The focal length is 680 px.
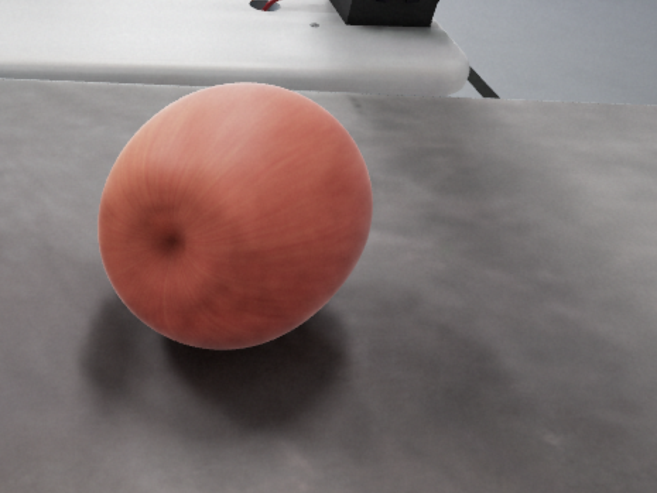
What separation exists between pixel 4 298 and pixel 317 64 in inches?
8.71

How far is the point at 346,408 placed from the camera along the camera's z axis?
193 mm

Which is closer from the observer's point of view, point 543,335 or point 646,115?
point 543,335

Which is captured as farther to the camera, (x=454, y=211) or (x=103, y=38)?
(x=103, y=38)

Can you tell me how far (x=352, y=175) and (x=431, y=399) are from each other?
68mm

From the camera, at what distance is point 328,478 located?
175 mm

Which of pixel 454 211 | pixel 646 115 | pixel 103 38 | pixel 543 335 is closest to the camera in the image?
pixel 543 335

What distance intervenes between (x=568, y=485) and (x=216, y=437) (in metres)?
0.09

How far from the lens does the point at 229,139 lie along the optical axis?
16.3 cm

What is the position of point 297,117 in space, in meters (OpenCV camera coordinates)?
(-0.009, -0.033, 0.176)

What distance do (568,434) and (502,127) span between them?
0.590ft

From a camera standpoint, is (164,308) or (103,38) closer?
(164,308)

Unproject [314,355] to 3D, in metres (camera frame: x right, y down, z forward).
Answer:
(-0.005, 0.032, 0.206)

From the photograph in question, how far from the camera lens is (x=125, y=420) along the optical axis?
0.564ft

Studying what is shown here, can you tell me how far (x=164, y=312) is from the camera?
0.17 metres

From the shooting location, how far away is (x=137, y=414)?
0.17 m

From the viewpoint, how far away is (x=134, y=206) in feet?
0.53

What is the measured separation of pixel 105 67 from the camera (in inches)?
12.77

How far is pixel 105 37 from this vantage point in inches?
13.55

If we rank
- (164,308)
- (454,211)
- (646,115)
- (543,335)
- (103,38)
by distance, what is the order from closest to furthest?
(164,308) → (543,335) → (454,211) → (103,38) → (646,115)

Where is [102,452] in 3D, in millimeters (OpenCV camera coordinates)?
(-56, 51, 163)

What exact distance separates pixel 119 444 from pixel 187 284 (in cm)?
4.5

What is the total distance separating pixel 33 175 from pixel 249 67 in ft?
0.46
